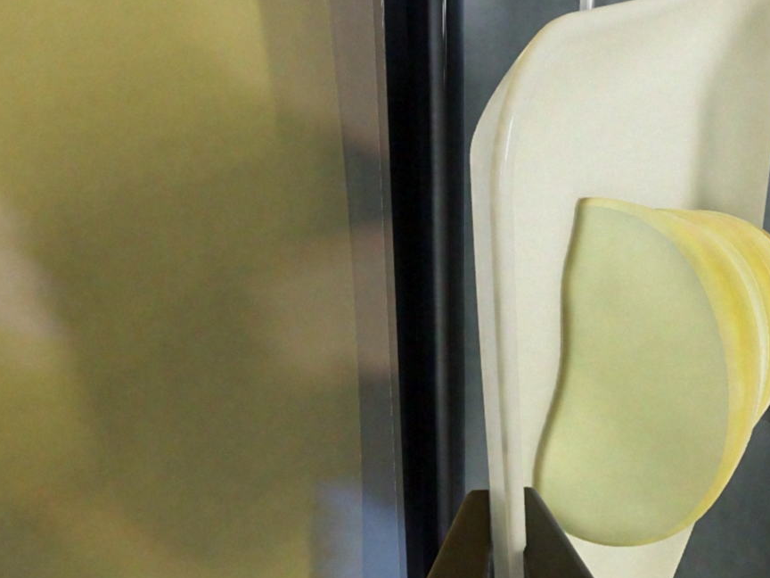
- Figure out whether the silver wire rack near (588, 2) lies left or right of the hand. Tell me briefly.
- Looks like right.
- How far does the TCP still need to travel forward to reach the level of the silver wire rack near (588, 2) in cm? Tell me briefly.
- 8.1cm more.
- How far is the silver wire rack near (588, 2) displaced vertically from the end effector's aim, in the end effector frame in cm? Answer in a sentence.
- Go 6.9cm up.
